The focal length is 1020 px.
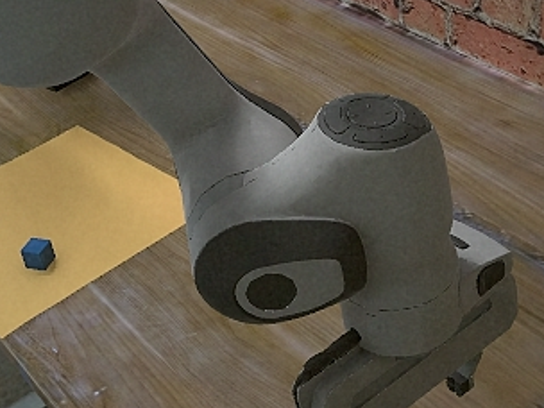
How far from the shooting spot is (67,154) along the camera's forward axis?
1.358 meters

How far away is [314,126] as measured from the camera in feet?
2.113

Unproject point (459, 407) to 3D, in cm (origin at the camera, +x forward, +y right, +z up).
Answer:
(91.7, 16.9, -18.3)

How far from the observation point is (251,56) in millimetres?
1523

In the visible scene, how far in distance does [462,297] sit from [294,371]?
305 mm

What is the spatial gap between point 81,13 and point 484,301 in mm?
382

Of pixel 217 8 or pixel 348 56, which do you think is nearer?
pixel 348 56

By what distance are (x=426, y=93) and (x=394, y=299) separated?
73.3 cm

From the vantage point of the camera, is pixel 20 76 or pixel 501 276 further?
pixel 501 276

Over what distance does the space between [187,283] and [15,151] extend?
1.333 ft

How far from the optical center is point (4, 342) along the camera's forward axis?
1.067 m

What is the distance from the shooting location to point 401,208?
635 millimetres

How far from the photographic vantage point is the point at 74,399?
0.986 metres

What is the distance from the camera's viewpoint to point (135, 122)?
1.406 meters

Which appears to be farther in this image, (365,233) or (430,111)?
(430,111)

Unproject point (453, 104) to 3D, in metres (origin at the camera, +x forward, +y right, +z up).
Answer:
(1.340, 0.238, 0.130)

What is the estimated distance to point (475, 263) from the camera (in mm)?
725

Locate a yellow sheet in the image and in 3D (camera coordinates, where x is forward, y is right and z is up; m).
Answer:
(17, 204), at (1.275, -0.317, -0.001)
